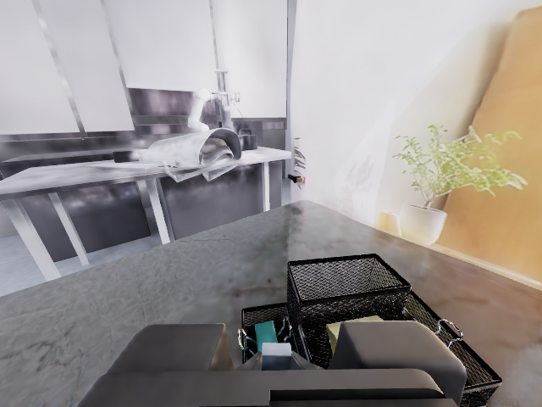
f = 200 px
Between the teal binder clip at 265,334 and the black mesh desk organizer at 304,342, which is further from where the shot was taken?
teal binder clip
Between the spot at 362,219 and the spot at 179,205, which is further from where the shot was taken?
spot at 179,205
Between the spot at 384,242 and the spot at 85,274, which is further from where the shot was taken?
spot at 384,242
Between the spot at 62,173 and the spot at 364,105, which is further from where the shot was taken?
spot at 62,173
